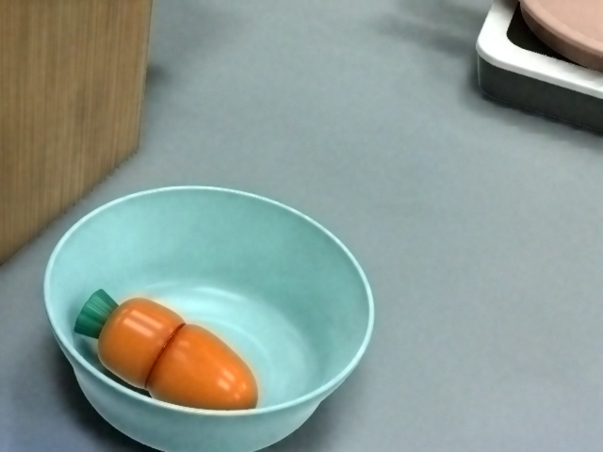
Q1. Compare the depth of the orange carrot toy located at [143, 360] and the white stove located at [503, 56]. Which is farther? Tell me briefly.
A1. The white stove lies farther out.

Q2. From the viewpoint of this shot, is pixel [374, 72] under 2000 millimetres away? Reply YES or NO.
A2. YES

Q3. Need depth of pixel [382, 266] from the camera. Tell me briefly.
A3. That's 572 millimetres.

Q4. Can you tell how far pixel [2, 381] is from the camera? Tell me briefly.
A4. Estimated at 480 millimetres.

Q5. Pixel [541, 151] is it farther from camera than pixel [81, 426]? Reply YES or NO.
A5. YES

